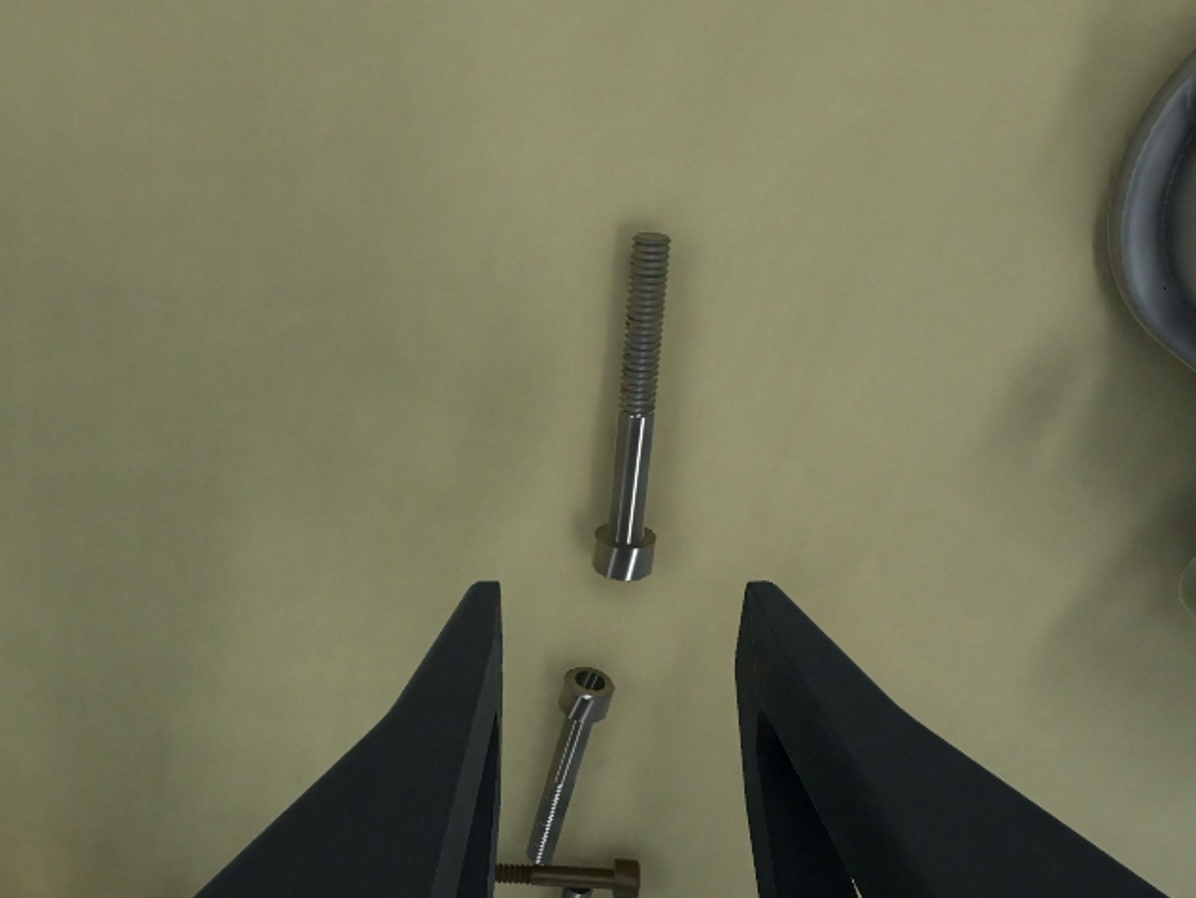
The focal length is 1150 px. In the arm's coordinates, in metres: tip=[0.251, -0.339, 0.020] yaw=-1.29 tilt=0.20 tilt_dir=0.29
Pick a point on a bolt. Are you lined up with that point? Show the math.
Bolt: at (580, 709)
Spot straight below the gripper: (605, 473)
Offset right in the image: about -0.003 m
Offset up in the image: about -0.038 m
Image right, in the arm's axes = (cos(yaw), sin(yaw)) = (cos(-1.29), sin(-1.29)) = (0.277, -0.961)
Image up, in the arm's axes = (-sin(yaw), cos(yaw)) = (0.961, 0.277)
Move = offset right * image right + offset up * image up = -0.003 * (0.277, -0.961) + (-0.038) * (0.961, 0.277) = (-0.037, -0.008) m
New position = tip + move = (0.251, -0.339) + (-0.037, -0.008) = (0.214, -0.347) m
Distance to move = sqrt((-0.037)^2 + (-0.008)^2) = 0.038 m
Lined up (within 0.02 m)? 0.038 >= 0.02, so no
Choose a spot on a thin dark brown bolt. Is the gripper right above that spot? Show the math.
Thin dark brown bolt: at (558, 876)
Spot straight below the gripper: (605, 473)
Offset right in the image: about -0.006 m
Offset up in the image: about -0.077 m
Image right, in the arm's axes = (cos(yaw), sin(yaw)) = (cos(-1.29), sin(-1.29)) = (0.277, -0.961)
Image up, in the arm's axes = (-sin(yaw), cos(yaw)) = (0.961, 0.277)
Move = offset right * image right + offset up * image up = -0.006 * (0.277, -0.961) + (-0.077) * (0.961, 0.277) = (-0.076, -0.016) m
New position = tip + move = (0.251, -0.339) + (-0.076, -0.016) = (0.175, -0.355) m
Distance to move = sqrt((-0.076)^2 + (-0.016)^2) = 0.078 m
Lined up (within 0.02 m)? 0.078 >= 0.02, so no
